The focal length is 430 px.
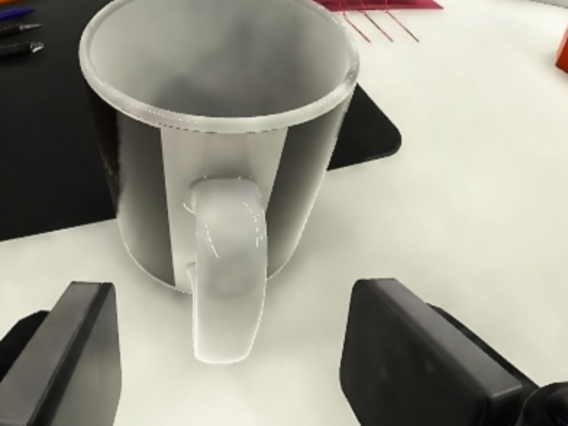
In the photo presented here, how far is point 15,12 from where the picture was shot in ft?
0.99

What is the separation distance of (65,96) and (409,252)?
0.748ft

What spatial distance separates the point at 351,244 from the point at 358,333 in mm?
141

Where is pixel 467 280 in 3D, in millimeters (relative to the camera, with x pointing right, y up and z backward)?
(93, -35, -203)

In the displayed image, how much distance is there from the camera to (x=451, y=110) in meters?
0.29

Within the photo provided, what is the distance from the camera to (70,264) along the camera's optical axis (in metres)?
0.18

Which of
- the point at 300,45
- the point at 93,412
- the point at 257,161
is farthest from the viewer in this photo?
the point at 300,45

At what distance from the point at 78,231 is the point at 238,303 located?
12.2 centimetres

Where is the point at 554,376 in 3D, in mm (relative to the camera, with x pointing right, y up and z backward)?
(135, -80, -174)

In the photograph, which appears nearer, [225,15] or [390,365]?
[390,365]

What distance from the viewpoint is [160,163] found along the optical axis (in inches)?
4.32

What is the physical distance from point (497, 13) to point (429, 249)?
40.1 centimetres

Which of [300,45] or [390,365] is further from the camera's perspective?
[300,45]

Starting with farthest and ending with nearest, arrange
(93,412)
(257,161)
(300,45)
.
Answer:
(300,45), (257,161), (93,412)

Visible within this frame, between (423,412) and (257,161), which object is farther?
(257,161)

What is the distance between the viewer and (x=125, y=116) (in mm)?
100

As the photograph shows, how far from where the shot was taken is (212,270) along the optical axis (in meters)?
0.10

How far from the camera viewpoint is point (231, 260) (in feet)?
0.32

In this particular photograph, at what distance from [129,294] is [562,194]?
274mm

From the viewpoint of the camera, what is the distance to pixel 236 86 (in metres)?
0.19

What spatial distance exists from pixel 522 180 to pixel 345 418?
193 millimetres

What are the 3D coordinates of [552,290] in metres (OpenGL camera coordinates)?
(0.150, -0.045, -0.205)

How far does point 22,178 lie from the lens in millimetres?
198
